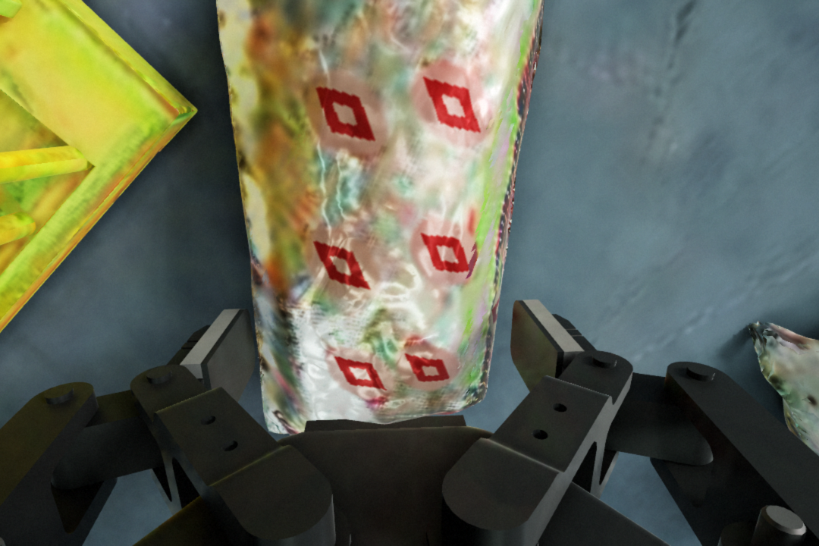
What planar nudge makes the fingers point straight at point x=14, y=143? left: 11.8 cm, then up: 5.9 cm
What move in the plane at right angles to the fingers makes the tool tip face point x=801, y=64 head-on? right: 14.3 cm, then up: 8.4 cm
Based on this wrist cam shot, is point x=769, y=101 left of where the TCP is now? no
I'd like the distance from the camera to point x=14, y=143. approx. 14.5 cm
Along the approach axis only, how far from the fingertips to point x=769, y=101? approx. 2.4 cm
